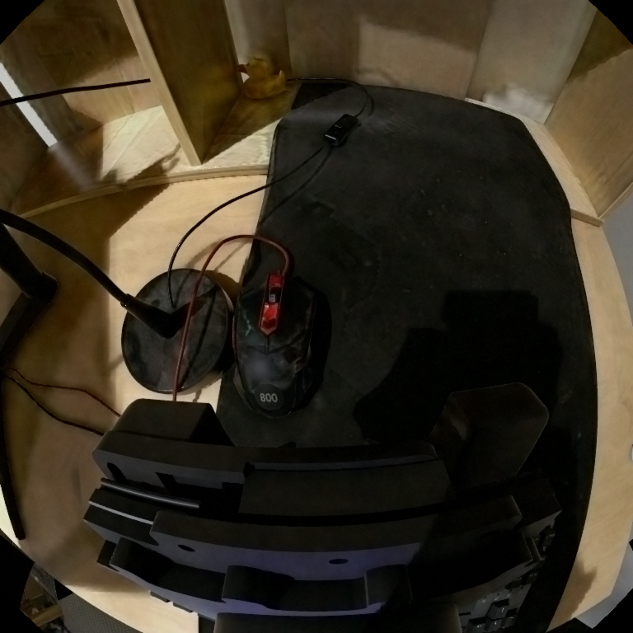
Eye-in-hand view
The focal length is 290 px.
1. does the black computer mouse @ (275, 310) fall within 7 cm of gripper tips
nope
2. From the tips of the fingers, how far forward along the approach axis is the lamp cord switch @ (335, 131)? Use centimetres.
22.7 cm
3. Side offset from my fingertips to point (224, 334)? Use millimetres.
left: 83 mm
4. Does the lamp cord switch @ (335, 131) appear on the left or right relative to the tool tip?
right
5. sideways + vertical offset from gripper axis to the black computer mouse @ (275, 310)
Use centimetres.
left: 3.9 cm; up: 4.4 cm
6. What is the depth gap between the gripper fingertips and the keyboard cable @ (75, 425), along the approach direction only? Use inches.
1.7 in
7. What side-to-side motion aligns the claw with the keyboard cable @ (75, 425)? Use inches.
left: 10.6 in
